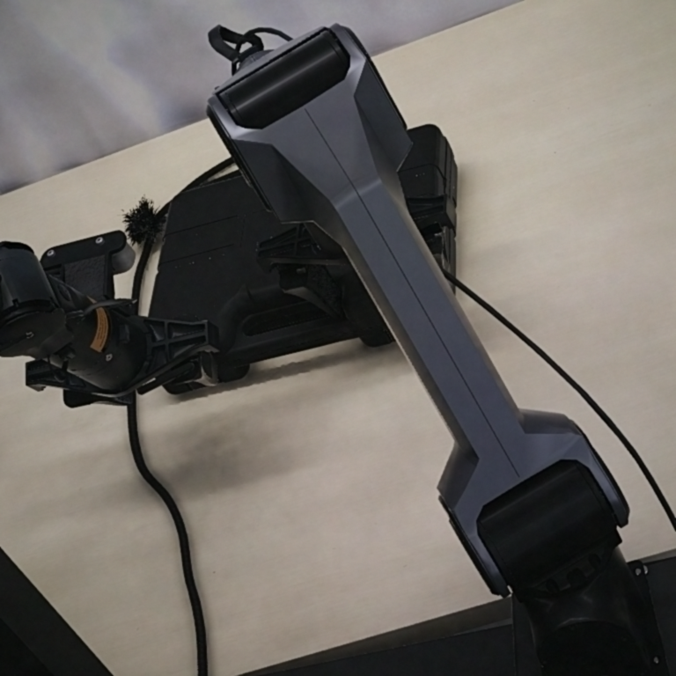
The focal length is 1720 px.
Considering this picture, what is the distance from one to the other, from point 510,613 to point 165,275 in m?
0.476

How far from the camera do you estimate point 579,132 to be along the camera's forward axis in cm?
153.2

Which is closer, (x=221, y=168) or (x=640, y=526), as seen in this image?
(x=640, y=526)

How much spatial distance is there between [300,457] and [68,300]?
25.7cm

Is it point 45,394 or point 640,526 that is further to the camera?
point 45,394

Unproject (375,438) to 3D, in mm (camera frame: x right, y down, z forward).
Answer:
(30, 81, 1377)

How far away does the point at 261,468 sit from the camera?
140.4 cm

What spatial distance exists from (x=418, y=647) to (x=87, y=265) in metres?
0.390

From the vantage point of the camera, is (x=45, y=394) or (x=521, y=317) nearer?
(x=521, y=317)

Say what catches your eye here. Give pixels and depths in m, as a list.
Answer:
- black cord (202,664): 1.279 m

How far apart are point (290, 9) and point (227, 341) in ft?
1.360

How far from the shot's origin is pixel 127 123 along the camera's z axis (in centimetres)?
178.5

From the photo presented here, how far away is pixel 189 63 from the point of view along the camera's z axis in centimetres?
173.9

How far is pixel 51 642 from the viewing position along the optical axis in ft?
3.326

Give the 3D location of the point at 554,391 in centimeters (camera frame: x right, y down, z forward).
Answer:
(16.8, 4.1, 133.5)

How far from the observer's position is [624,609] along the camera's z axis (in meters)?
1.050

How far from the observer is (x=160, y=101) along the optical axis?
1773 mm

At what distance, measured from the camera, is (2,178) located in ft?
5.981
